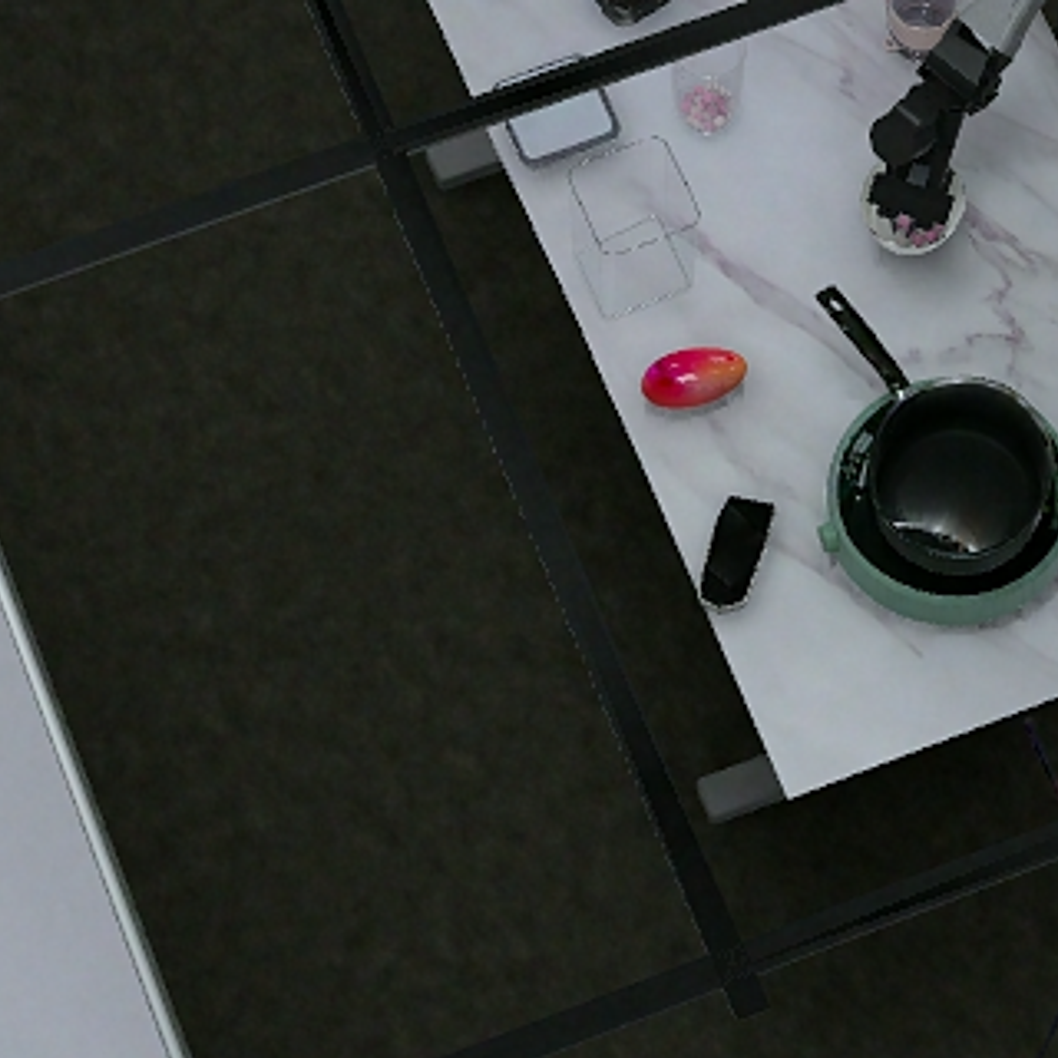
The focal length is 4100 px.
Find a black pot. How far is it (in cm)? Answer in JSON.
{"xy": [943, 444], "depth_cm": 451.0}
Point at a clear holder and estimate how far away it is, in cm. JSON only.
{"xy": [629, 249], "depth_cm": 447.6}
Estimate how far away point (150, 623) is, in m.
5.264
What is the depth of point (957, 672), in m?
4.489
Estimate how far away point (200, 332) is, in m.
5.411
